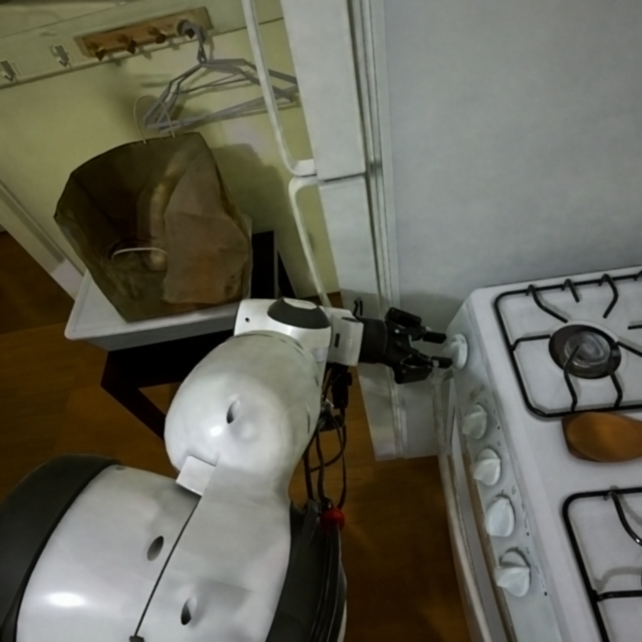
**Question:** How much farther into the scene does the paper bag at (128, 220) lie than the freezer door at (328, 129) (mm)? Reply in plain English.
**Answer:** The paper bag at (128, 220) sits 746 millimetres further back.

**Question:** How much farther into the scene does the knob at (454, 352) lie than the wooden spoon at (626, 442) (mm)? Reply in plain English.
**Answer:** The knob at (454, 352) sits 187 millimetres further back.

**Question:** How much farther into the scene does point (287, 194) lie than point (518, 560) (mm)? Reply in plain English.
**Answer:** Point (287, 194) sits 1048 millimetres further back.

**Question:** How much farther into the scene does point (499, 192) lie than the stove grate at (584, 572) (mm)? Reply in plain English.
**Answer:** Point (499, 192) sits 172 millimetres further back.

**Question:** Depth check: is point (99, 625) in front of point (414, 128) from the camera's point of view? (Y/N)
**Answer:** Y

